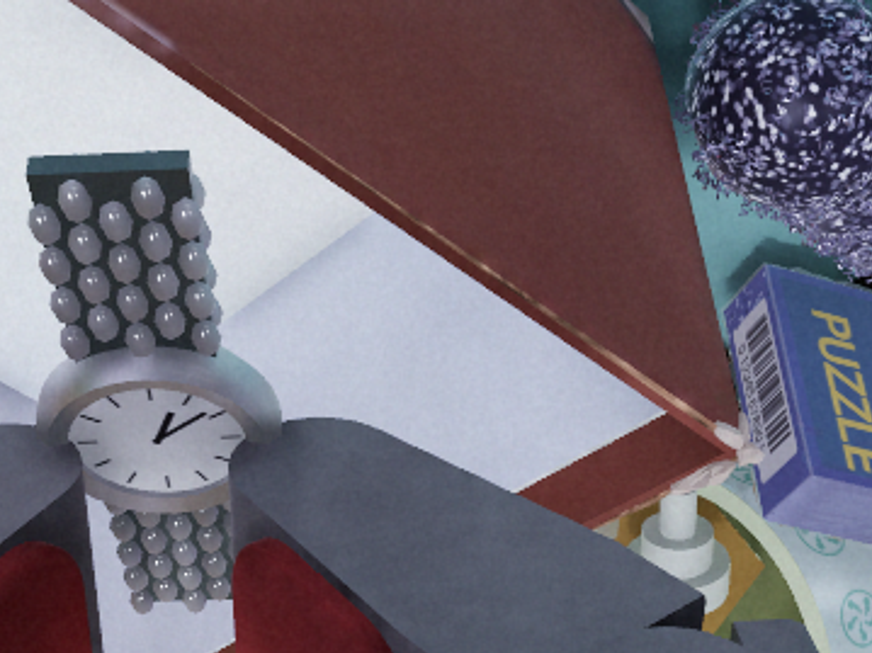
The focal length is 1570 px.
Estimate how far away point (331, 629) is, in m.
0.149
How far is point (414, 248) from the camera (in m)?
0.326
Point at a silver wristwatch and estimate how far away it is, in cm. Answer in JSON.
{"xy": [105, 270], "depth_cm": 15.4}
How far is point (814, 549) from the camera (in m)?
0.341
